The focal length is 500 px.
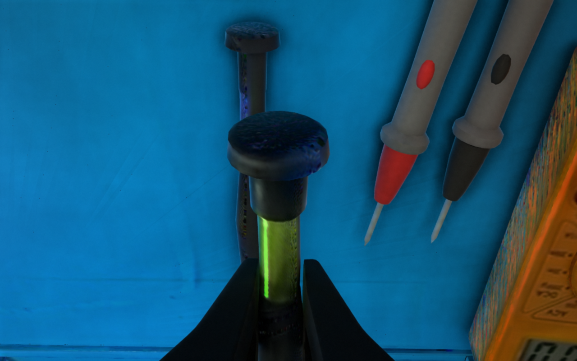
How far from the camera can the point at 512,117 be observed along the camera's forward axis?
14.8 cm

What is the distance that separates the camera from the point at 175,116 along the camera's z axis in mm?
147

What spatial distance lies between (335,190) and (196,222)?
47mm

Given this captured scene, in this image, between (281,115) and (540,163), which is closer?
(281,115)

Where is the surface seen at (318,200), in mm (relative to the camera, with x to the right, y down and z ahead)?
(10, 7, 163)

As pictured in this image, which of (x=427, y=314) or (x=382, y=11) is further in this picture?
(x=427, y=314)

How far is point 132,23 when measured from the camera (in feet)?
0.43

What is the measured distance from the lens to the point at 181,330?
0.645 ft

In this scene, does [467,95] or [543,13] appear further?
[467,95]

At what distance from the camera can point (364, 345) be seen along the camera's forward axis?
75 millimetres

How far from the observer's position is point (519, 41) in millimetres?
125

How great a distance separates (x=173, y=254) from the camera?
6.90 inches

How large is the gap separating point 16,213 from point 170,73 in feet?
0.24

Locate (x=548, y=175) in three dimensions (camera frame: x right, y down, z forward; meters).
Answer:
(0.072, -0.001, 0.140)

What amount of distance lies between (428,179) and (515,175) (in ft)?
0.09

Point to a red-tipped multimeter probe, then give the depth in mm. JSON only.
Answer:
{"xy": [444, 38], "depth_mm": 124}

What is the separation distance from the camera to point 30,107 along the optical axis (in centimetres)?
14.5

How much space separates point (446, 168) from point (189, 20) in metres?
0.09

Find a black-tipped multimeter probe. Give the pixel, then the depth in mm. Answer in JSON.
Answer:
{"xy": [528, 25], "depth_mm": 123}
